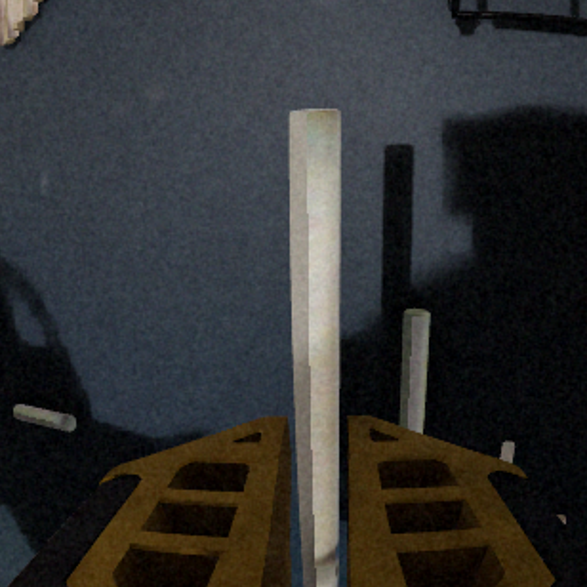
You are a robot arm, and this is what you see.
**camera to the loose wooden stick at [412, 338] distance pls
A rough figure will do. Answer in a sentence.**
In this image, the depth of the loose wooden stick at [412, 338] is roughly 13 cm.

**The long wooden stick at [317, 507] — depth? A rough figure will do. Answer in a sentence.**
From where the picture was taken, the long wooden stick at [317, 507] is about 10 cm away.

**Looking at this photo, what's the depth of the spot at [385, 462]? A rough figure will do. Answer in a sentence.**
The distance between the lens and the spot at [385, 462] is 7 cm.

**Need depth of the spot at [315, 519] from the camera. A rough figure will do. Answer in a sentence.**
The spot at [315, 519] sits 10 cm from the camera.

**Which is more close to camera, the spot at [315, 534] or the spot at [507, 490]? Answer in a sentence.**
Of the spot at [315, 534] and the spot at [507, 490], the one in front from the camera's view is the spot at [507, 490].

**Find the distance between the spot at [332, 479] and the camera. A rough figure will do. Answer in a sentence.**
The distance between the lens and the spot at [332, 479] is 9 cm.

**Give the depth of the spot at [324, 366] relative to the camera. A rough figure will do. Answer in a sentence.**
The scene depth at the spot at [324, 366] is 9 cm.

